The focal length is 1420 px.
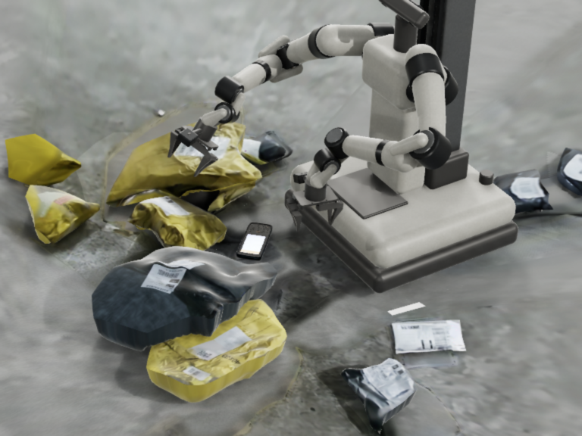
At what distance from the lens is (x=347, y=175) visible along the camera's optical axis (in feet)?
13.017

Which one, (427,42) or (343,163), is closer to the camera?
(427,42)

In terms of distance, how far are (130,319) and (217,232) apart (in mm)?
526

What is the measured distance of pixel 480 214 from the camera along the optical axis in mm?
3863

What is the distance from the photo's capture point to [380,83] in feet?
12.193

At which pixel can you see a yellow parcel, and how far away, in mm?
(239, 359), 3465 mm

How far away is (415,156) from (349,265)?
0.560 m

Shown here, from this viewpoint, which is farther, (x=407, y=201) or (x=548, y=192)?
(x=548, y=192)

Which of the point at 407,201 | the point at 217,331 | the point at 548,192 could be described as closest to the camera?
the point at 217,331

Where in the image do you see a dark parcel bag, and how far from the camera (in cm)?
(189, 294), 355.9 cm

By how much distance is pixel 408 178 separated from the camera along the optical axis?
3845 millimetres

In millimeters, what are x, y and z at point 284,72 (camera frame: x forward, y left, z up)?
(4001, 18, 411)

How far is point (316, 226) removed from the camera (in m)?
3.960

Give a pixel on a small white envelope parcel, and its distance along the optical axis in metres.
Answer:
[430, 334], 3.686 metres

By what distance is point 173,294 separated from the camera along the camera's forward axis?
11.701 feet

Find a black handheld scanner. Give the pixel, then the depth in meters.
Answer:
(247, 246), 3.985 meters

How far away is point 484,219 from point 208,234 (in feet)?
2.514

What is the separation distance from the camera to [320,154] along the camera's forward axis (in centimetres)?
361.1

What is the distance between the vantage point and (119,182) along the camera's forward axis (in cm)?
415.2

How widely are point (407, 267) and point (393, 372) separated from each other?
1.299 feet

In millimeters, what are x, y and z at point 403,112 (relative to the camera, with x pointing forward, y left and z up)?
(3720, -295, 277)
